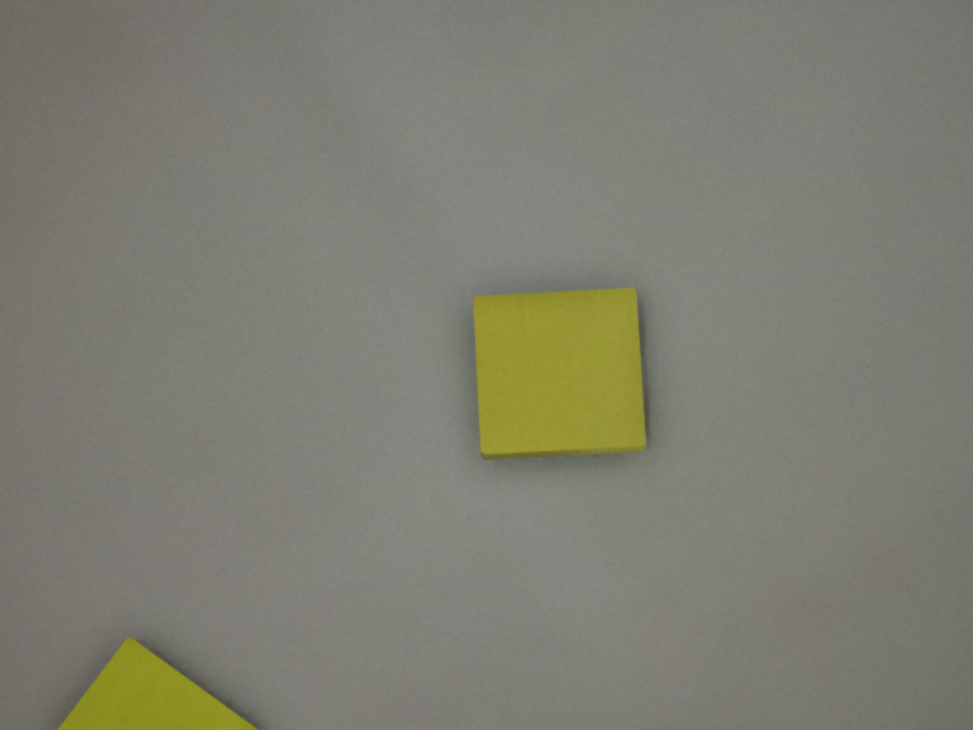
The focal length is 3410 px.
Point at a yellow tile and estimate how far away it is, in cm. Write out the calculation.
Pixel: (531, 402)
Opposite edges: (555, 291), (563, 456)
Size in pixels = sqrt((563 - 555)^2 + (456 - 291)^2) = 165 px
True size ≈ 2.6 cm
Distance from the camera = focal length * true size / size in pixels = 3410 * 2.6 / 165 = 53.7 cm
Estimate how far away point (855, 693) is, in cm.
51.4
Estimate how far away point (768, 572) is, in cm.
52.0
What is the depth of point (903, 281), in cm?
53.2
